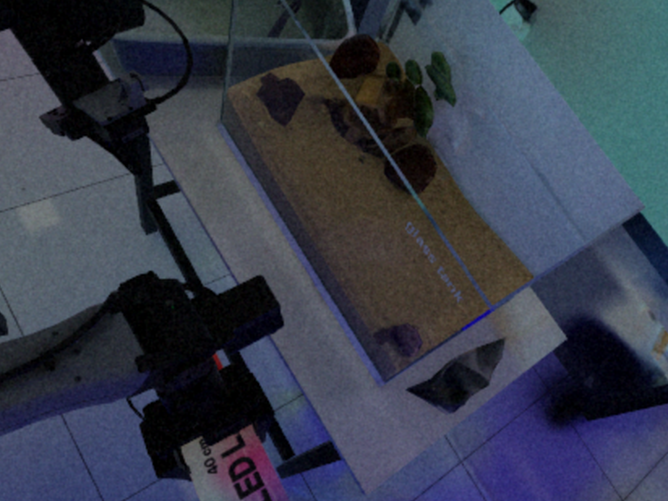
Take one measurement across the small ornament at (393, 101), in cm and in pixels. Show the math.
True size ≈ 12.2 cm
Edge pixels: (382, 74), (411, 142)
Size in pixels = √((411 - 382)² + (142 - 74)²) = 74 px
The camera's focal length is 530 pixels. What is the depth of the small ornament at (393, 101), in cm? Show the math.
Depth = focal length × true size / size in pixels = 530 × 12.2 / 74 = 87.4 cm
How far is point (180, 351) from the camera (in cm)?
39.7
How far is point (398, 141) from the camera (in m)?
0.916
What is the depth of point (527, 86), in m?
0.754
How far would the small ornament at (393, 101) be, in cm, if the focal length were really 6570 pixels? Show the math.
Depth = focal length × true size / size in pixels = 6570 × 12.2 / 74 = 1083.2 cm
